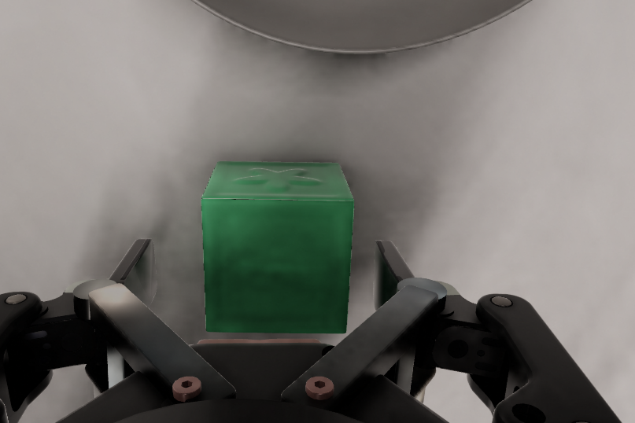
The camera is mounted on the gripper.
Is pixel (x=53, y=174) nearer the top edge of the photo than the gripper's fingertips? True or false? True.
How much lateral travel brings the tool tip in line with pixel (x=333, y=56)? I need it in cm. About 2.8 cm to the right.
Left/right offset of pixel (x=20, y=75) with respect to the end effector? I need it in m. Just about 0.104 m to the left.
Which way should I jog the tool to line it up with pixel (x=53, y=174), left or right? My answer: left.
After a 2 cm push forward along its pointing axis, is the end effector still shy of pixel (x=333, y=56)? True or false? True
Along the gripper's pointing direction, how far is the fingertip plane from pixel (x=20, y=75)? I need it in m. It's 0.043 m.
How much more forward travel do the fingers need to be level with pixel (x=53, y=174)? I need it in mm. 42 mm in the pointing direction.
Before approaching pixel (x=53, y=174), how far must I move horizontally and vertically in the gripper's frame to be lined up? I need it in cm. It's 9.7 cm to the left and 2.0 cm up.
